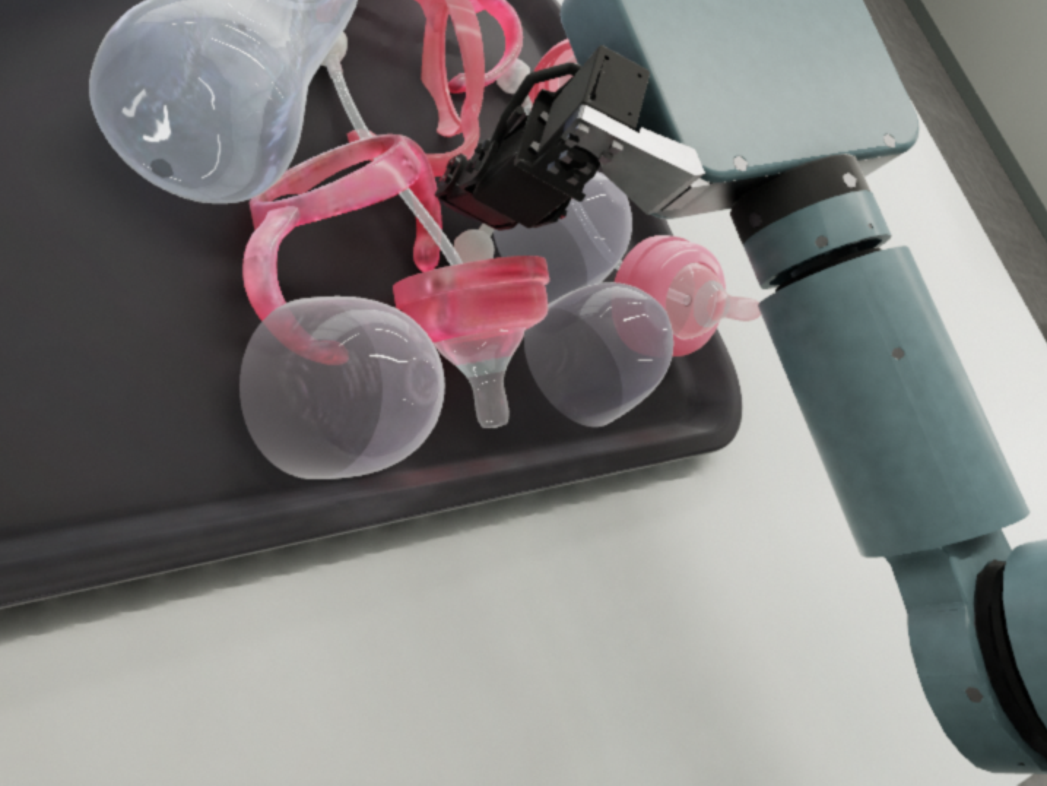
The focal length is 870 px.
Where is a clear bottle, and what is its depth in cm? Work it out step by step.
Pixel: (225, 44)
Edge pixels: (125, 11), (307, 87)
Size in pixels = √((307 − 125)² + (87 − 11)²) = 197 px
Real size ≈ 6.0 cm
Distance from the camera = focal length × real size ÷ size in pixels = 870 × 6.0 ÷ 197 = 26.5 cm
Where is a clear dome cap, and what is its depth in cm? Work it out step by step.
Pixel: (313, 386)
Edge pixels: (239, 387), (443, 387)
Size in pixels = 443 − 239 = 204 px
Real size ≈ 6.3 cm
Distance from the camera = focal length × real size ÷ size in pixels = 870 × 6.3 ÷ 204 = 26.9 cm
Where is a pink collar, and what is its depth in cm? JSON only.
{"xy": [475, 317], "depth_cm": 30.7}
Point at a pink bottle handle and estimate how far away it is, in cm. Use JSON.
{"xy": [472, 54], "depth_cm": 37.0}
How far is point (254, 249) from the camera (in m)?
0.285
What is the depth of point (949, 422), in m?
0.251
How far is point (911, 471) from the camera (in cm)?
25.2
